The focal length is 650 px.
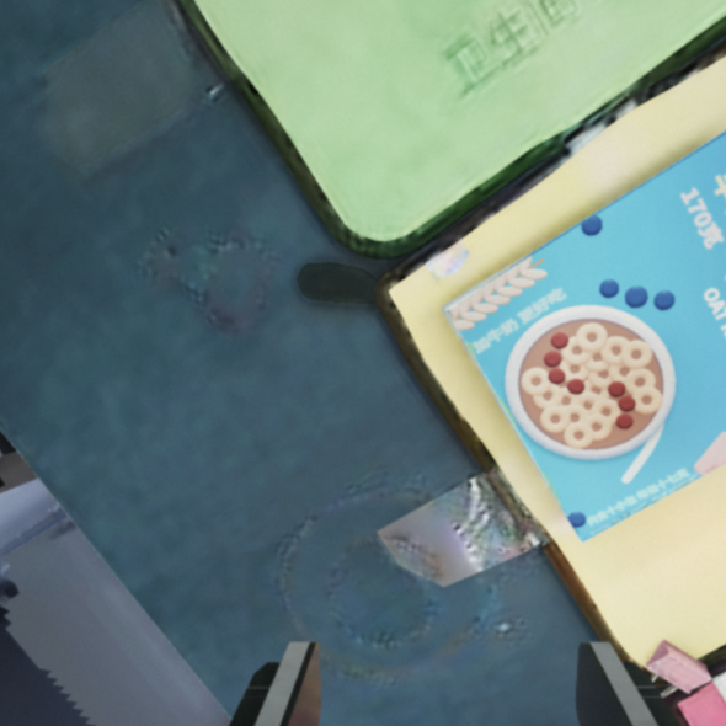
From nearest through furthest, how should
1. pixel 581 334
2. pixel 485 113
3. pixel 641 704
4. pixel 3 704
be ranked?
pixel 641 704 < pixel 581 334 < pixel 485 113 < pixel 3 704

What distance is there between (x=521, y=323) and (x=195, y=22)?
222 millimetres

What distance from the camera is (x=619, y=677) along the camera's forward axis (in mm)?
130

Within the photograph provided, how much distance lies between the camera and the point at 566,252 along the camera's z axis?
0.306 metres

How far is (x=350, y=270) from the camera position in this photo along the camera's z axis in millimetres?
359

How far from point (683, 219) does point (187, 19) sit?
26.4 cm

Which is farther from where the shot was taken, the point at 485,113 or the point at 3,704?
the point at 3,704

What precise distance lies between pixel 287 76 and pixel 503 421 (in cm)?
20.9

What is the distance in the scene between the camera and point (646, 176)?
1.112ft

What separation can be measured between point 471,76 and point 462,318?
0.126m

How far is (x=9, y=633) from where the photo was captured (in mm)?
494

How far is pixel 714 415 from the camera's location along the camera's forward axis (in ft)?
0.989

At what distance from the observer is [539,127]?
1.130 feet

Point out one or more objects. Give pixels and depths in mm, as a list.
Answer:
- pink binder clip (689, 671): 338 mm
- clear tape (159, 65): 368 mm
- blue food box (679, 303): 301 mm

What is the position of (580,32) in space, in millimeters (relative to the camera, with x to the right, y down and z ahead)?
(110, -161, 340)

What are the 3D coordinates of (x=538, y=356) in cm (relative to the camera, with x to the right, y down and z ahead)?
(8.6, -0.2, 31.0)

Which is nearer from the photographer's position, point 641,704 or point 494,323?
point 641,704

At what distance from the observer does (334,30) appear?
35.3cm
